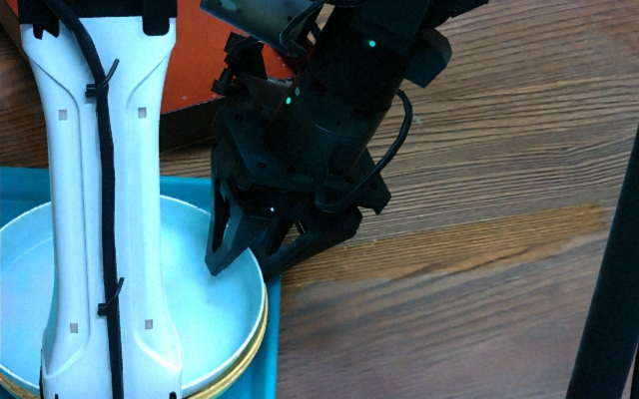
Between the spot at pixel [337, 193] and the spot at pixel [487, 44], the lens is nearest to the spot at pixel [337, 193].
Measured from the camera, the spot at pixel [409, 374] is 107.1 centimeters away.
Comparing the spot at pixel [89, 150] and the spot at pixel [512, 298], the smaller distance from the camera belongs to the spot at pixel [89, 150].
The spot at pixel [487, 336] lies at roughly 109.9 centimeters from the camera.
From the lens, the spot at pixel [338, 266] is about 113.8 centimeters away.
